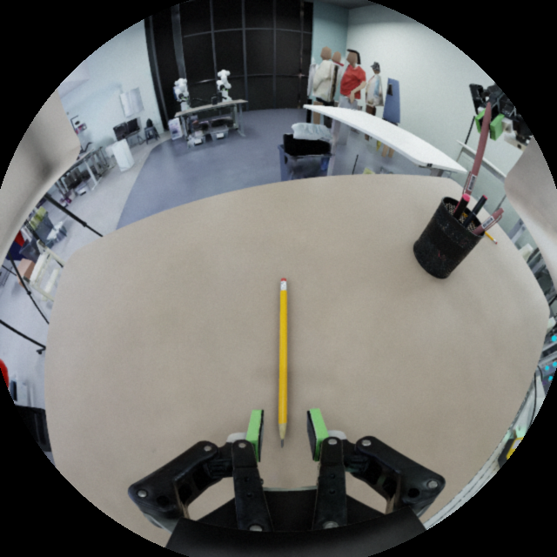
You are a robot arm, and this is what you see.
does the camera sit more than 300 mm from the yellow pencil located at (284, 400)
nope
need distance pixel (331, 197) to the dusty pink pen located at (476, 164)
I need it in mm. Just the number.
256
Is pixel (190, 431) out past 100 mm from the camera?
yep
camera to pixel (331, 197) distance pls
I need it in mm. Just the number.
342
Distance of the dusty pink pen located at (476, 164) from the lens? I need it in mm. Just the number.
128
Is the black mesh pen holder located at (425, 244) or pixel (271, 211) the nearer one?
black mesh pen holder located at (425, 244)
